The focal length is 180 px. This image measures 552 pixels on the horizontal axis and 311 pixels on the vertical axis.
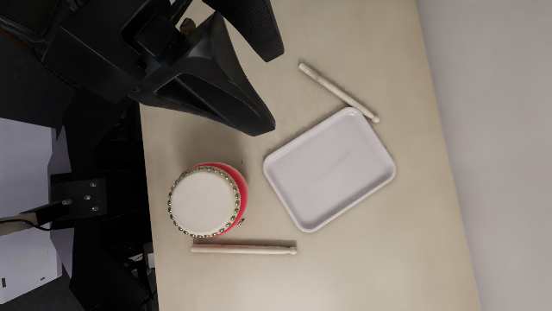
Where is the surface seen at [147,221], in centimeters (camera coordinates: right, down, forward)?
(-39.5, 20.3, 56.2)

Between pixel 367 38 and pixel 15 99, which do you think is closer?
pixel 367 38

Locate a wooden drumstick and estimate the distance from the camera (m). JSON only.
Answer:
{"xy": [211, 249], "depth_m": 0.387}

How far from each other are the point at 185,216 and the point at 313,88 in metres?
0.378

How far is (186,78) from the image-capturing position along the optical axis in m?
0.091

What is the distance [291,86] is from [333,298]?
1.598ft

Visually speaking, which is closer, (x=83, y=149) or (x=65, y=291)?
(x=83, y=149)

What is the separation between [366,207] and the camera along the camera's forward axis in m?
0.418

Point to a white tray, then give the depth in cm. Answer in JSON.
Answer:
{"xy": [342, 144], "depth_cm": 42.4}

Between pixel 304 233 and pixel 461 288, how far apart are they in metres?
0.376

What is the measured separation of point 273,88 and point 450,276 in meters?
0.589

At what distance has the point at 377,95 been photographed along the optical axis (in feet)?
1.437

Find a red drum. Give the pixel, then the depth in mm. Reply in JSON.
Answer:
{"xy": [193, 198], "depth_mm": 305}

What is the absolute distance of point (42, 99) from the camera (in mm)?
1154

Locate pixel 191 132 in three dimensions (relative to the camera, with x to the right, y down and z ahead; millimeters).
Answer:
(-195, -52, 418)

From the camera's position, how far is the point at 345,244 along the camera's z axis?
41.1 cm

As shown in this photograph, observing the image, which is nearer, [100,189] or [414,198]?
[100,189]

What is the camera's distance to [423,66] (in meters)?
0.447

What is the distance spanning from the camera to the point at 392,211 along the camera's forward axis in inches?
16.51

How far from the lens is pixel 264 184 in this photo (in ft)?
1.362
